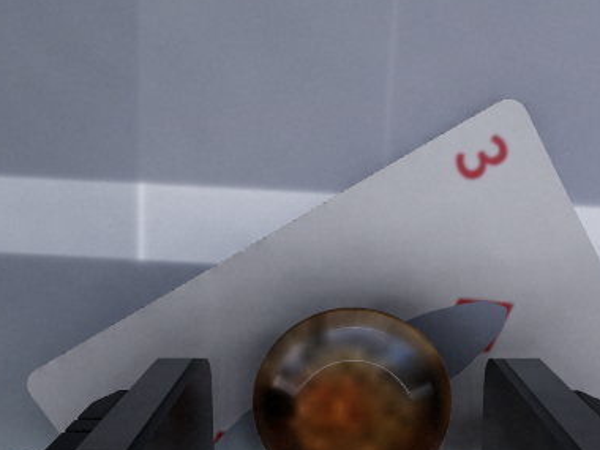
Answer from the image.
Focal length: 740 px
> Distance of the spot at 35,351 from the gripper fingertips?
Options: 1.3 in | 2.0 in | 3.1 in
2.0 in
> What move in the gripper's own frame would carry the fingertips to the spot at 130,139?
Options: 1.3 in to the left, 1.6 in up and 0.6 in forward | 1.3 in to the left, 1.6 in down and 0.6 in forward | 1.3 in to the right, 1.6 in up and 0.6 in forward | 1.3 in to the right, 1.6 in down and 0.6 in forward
1.3 in to the left, 1.6 in up and 0.6 in forward
